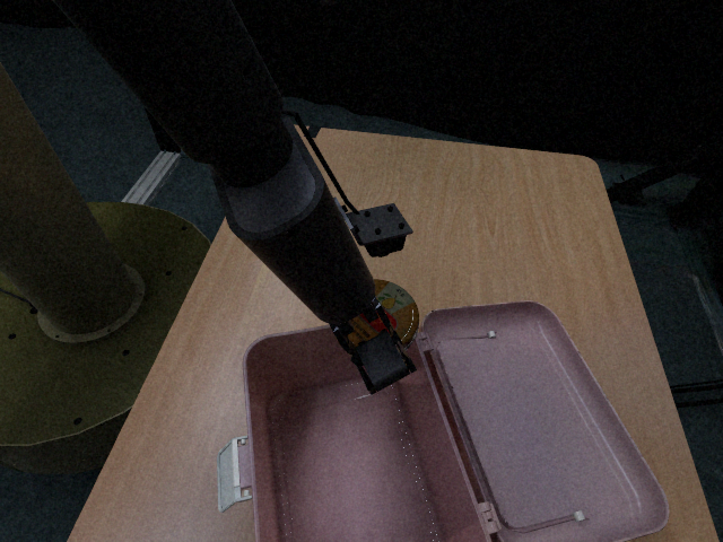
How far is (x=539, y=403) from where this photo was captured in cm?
40.6

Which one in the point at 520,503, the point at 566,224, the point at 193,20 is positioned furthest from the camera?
the point at 566,224

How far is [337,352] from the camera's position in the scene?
0.44m

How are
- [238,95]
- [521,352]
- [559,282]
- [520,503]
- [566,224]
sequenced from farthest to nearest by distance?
[566,224] > [559,282] > [521,352] > [520,503] > [238,95]

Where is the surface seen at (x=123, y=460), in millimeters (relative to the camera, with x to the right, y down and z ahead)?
(-241, 191, 446)

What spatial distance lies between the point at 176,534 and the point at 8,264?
0.50 meters

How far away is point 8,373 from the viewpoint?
0.77 meters

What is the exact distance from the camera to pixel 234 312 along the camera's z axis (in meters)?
0.56

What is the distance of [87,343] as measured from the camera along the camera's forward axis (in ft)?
2.63

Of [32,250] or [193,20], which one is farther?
[32,250]

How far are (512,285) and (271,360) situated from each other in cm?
34.9

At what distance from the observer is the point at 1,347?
2.615 ft

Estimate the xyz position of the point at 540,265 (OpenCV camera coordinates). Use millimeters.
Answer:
(255, -7, 626)

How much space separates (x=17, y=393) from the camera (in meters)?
0.74

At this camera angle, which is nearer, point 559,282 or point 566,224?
point 559,282

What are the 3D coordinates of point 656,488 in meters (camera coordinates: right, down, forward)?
(0.235, 0.173, 0.350)

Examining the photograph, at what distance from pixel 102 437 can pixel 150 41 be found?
2.634 feet

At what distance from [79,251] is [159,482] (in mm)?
432

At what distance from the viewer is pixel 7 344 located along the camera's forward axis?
80.0 centimetres

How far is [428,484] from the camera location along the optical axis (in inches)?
16.90

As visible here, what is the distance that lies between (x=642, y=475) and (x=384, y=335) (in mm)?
261

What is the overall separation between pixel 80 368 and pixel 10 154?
394mm

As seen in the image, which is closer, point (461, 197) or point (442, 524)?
point (442, 524)
